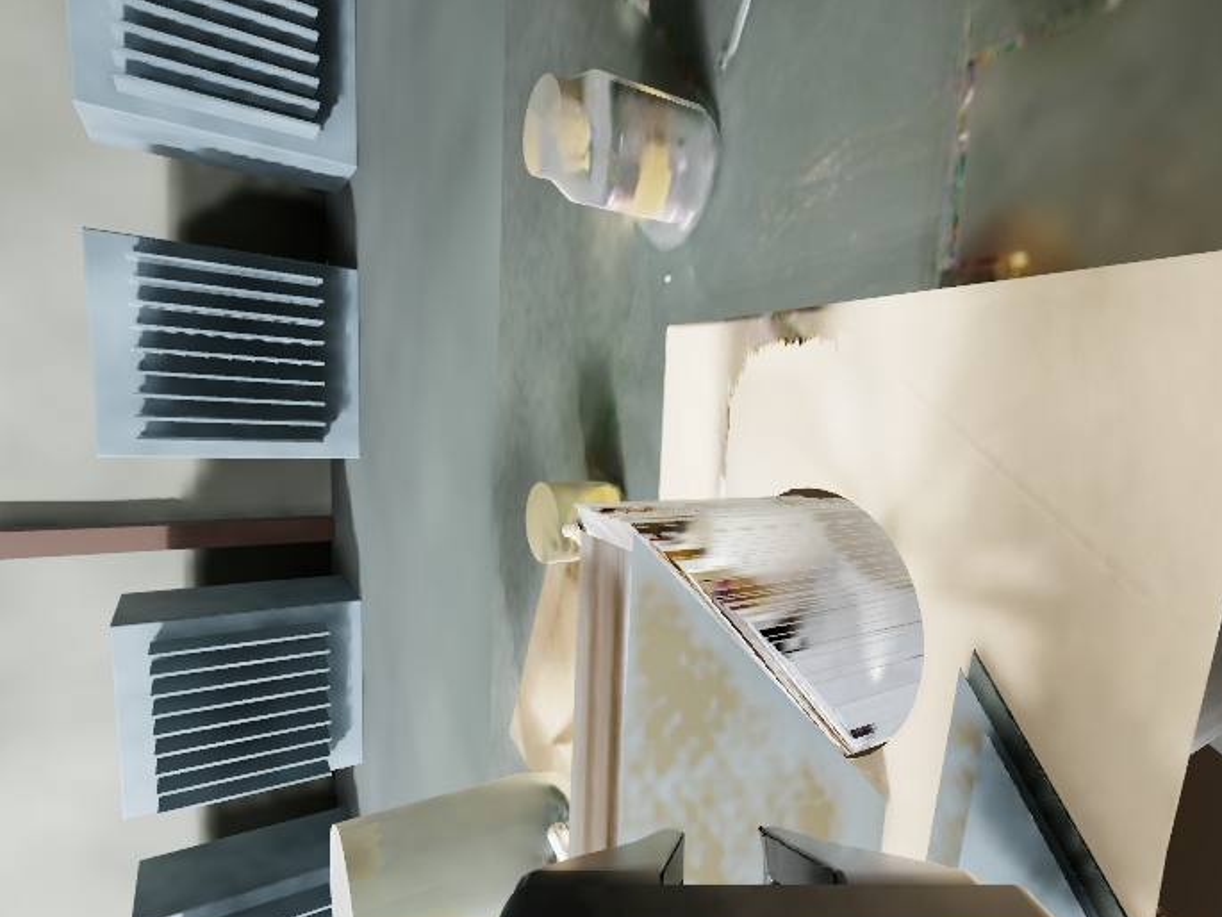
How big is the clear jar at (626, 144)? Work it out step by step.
Real size ~ 30.5 cm
Endpoints: (524, 122), (718, 164)
Size in the image = sqrt((718 - 524)**2 + (164 - 122)**2) = 198 px
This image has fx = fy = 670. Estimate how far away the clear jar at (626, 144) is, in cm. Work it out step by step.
Distance from the camera = focal length * real size / size in the image = 670 * 30.5 / 198 = 103.2 cm
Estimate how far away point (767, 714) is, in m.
0.218
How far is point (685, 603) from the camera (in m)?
0.203
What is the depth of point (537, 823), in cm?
145.3
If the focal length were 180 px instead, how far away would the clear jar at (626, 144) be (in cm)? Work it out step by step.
Distance from the camera = focal length * real size / size in the image = 180 * 30.5 / 198 = 27.7 cm
